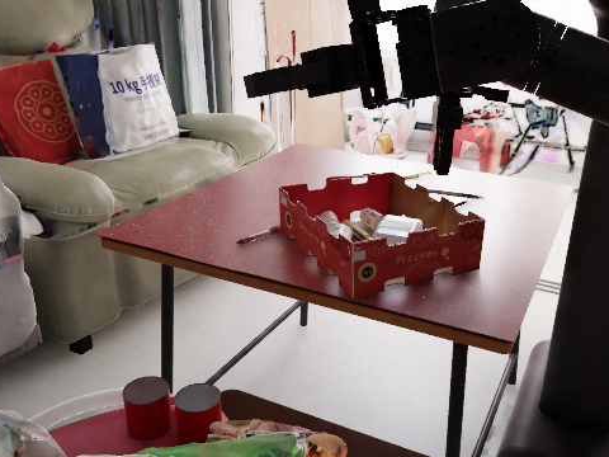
What's the camera's distance to the surface at (272, 268), in cm?

about 102.7 centimetres

Depth reading at the surface at (171, 207), in cm?

about 130.4 centimetres

Distance of the red cardboard tray at (366, 271) from the lens, in cm?

about 92.0 centimetres

What distance separates the red cardboard tray at (366, 271) from the red tin can at (141, 417), in cm?

about 39.5 centimetres

How much distance separates the camera from the red tin can at (141, 417), in cm?

about 90.3 centimetres

How far back from the lens is the surface at (515, 64), in cm?

about 56.3 centimetres

Length of the straight line joining the surface at (593, 331) and the surface at (267, 74), in cm?

about 72.6 centimetres

